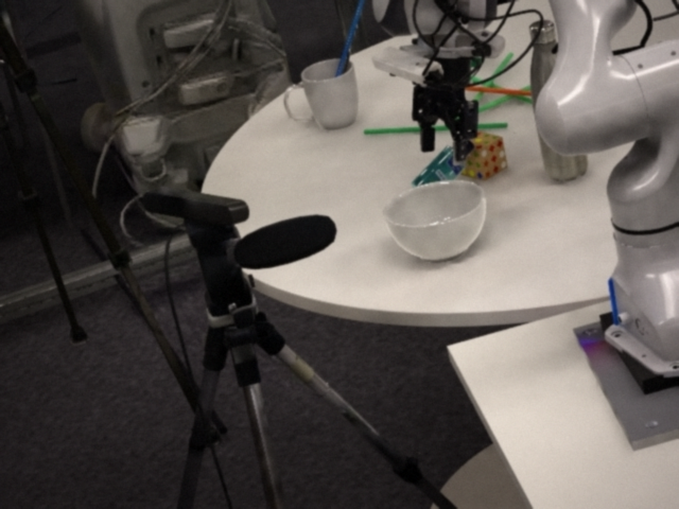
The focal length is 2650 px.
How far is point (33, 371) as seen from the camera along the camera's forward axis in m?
5.526

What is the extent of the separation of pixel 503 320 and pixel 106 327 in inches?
79.49

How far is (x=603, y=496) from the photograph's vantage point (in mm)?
3266

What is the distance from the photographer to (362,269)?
3957mm

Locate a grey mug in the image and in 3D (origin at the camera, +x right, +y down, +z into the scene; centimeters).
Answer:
(333, 93), at (-1.0, -26.7, 440.3)

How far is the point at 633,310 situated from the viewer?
3487 mm

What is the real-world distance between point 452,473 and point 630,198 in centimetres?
146.9

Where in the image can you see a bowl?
(444, 215)

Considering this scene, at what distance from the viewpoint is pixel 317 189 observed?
13.940 feet

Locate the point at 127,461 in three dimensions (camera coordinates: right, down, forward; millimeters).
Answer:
(-407, 399, 5102)

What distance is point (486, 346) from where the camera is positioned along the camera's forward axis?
367.2cm

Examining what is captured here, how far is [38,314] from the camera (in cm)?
576.5

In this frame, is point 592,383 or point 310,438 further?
point 310,438

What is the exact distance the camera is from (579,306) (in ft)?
12.248

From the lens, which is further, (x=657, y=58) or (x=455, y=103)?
(x=455, y=103)

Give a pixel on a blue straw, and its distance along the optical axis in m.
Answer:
(351,35), 4.444 m

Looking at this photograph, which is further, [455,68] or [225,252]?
[455,68]

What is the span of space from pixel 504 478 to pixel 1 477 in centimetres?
103.6

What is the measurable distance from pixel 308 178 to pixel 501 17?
0.545 meters

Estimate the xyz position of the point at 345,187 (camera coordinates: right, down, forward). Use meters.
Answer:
(0.009, -0.108, 4.234)
